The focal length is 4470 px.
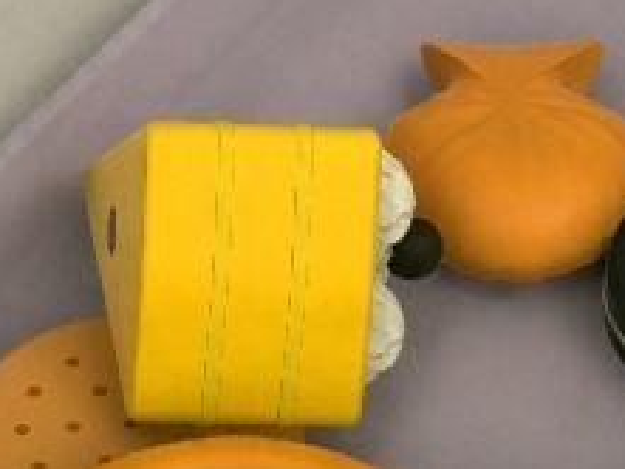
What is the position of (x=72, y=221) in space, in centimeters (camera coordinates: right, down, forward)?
(-3.5, -0.2, 65.3)

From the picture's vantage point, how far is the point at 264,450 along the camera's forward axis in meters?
0.58

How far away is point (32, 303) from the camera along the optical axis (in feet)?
2.10

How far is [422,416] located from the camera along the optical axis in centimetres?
62.4

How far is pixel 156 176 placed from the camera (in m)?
0.59

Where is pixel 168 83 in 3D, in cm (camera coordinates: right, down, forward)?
(-2.2, -2.3, 67.1)

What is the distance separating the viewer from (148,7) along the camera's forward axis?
67.1cm

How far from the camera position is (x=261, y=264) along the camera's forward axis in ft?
1.96

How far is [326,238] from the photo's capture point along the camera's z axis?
59.8cm

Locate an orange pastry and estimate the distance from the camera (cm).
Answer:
(487, 131), 64.5 cm

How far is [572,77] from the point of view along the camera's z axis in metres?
0.67
